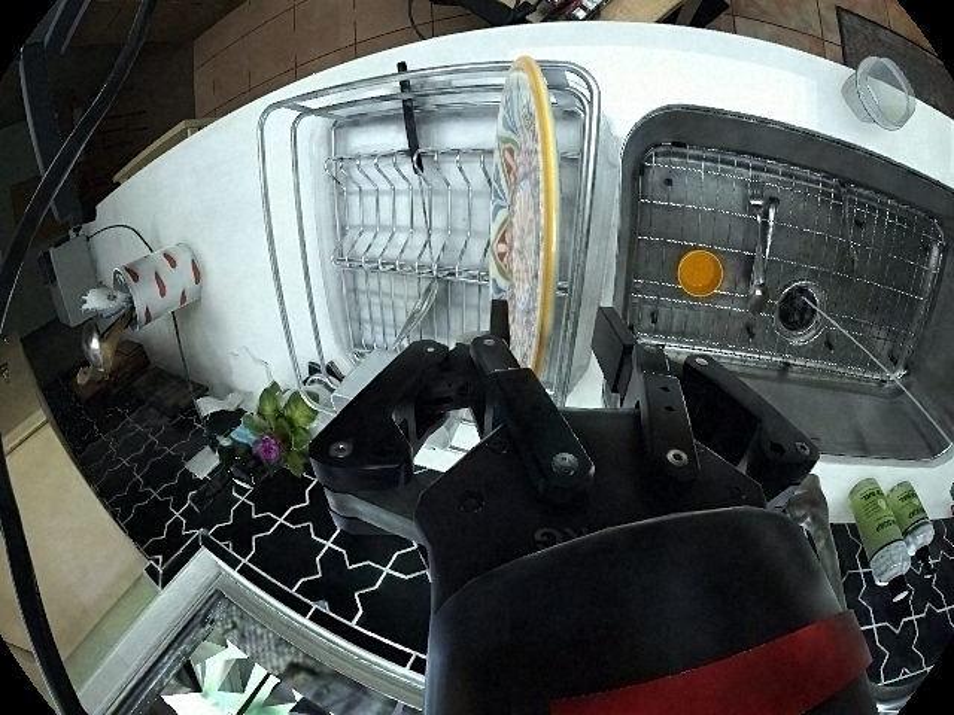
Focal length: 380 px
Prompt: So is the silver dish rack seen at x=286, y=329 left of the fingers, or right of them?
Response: Confirmed: left.

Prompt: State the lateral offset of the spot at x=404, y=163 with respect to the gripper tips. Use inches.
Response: That's 5.0 inches to the left.

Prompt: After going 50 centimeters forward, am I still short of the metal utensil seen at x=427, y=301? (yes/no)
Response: No.

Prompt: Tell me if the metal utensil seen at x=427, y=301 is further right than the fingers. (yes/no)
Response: No.

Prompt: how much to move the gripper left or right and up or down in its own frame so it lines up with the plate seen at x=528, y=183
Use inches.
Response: You'd move 0.1 inches to the left and 2.0 inches up.

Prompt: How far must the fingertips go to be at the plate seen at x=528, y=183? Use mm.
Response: Distance is 120 millimeters.

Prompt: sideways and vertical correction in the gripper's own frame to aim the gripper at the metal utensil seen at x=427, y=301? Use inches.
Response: To line the gripper up with the metal utensil seen at x=427, y=301 in its own frame, it should move 3.6 inches to the left and 3.2 inches down.

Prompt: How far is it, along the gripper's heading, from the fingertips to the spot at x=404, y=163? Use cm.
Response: Looks like 30.4 centimeters.

